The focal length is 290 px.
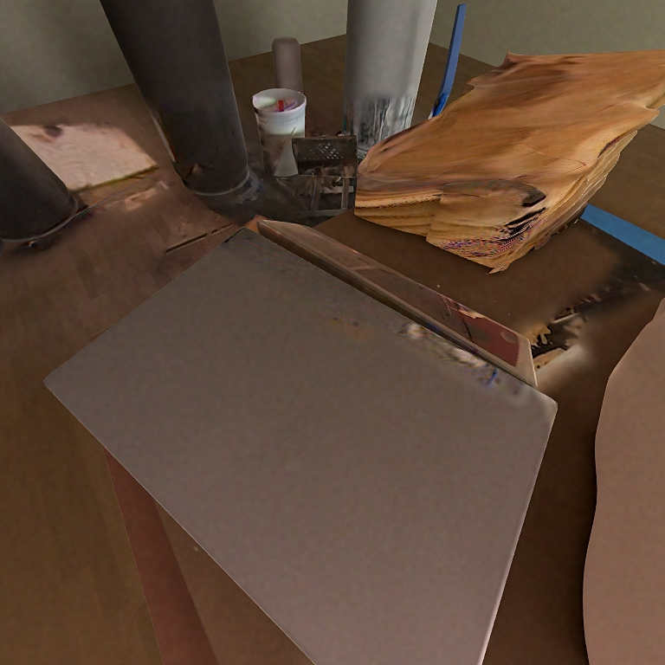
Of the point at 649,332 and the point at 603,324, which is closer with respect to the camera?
the point at 649,332

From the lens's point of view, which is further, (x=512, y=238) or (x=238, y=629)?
(x=512, y=238)

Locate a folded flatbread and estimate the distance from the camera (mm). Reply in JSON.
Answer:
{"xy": [529, 131], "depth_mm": 372}

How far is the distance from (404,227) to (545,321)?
23.9 cm

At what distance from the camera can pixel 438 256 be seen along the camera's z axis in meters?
0.44

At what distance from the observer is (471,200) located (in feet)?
1.21

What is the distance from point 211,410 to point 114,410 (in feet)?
0.23

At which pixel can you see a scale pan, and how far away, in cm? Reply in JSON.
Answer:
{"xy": [406, 469], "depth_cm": 19.8}

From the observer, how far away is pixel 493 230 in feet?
1.26

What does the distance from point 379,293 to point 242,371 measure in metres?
0.15

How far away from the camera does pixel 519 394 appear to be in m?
0.23

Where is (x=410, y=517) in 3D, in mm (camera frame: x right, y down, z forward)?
(50, 118, 184)

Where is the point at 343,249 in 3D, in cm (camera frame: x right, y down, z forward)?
(1.4, -10.9, 37.9)

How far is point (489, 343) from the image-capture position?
289 mm

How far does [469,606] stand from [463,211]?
39.9cm

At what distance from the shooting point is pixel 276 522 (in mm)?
181

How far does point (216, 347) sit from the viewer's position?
24.3 centimetres

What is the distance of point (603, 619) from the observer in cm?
19.2

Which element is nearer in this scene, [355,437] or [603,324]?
[355,437]
